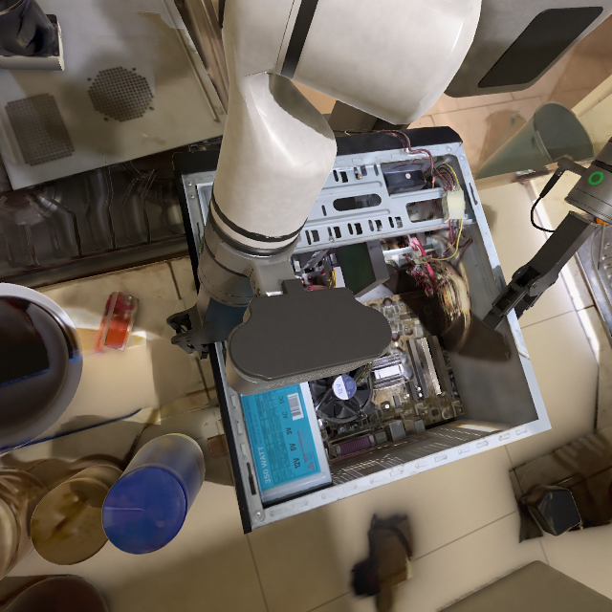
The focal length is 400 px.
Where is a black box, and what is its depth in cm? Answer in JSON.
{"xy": [557, 513], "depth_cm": 60.3}
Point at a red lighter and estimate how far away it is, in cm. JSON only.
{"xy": [120, 332], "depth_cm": 53.5}
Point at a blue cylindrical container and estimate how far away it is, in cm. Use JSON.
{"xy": [179, 456], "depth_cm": 40.2}
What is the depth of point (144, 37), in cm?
67.7
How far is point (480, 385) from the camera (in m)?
0.558
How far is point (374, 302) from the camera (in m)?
0.613
